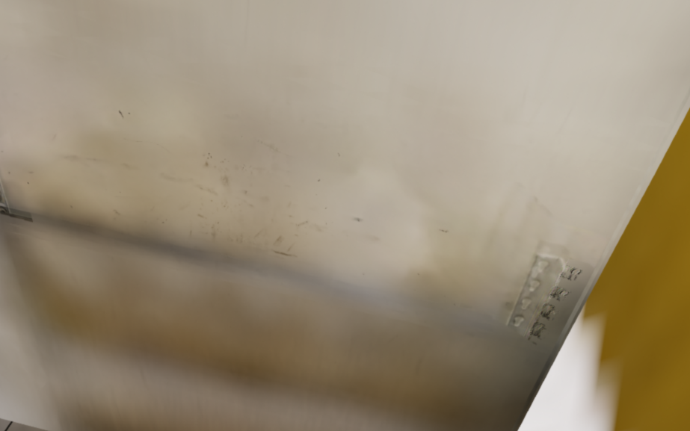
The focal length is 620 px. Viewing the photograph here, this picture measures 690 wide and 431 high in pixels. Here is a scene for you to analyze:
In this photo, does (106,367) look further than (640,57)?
Yes

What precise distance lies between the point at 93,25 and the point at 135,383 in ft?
2.476

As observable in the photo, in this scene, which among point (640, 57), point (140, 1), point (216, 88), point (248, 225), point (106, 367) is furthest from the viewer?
point (106, 367)

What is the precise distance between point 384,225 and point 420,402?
40.0 cm

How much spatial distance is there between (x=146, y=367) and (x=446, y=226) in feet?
2.251

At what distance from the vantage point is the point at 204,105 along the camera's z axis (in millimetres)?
813

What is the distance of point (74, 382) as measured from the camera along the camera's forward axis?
4.228ft

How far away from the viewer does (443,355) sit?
3.360ft

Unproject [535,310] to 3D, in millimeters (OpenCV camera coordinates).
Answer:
(281, 140, 927)

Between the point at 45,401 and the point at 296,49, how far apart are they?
3.454 ft

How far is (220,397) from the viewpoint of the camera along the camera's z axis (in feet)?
4.002

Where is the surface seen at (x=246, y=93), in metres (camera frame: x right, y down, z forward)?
(-0.125, -0.155, 0.790)

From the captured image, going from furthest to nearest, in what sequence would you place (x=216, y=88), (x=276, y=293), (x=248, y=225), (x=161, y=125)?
1. (x=276, y=293)
2. (x=248, y=225)
3. (x=161, y=125)
4. (x=216, y=88)

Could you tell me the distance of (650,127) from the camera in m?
0.720

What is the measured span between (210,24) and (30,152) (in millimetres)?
383

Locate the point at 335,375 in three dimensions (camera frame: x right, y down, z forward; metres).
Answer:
(-0.017, 0.284, 1.109)

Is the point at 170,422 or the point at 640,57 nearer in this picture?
the point at 640,57

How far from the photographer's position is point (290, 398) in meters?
1.177

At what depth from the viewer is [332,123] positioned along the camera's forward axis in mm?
794

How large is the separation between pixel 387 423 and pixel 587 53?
0.767 meters

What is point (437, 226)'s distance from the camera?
0.865 meters

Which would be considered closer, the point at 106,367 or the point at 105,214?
the point at 105,214

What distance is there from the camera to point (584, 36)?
672mm
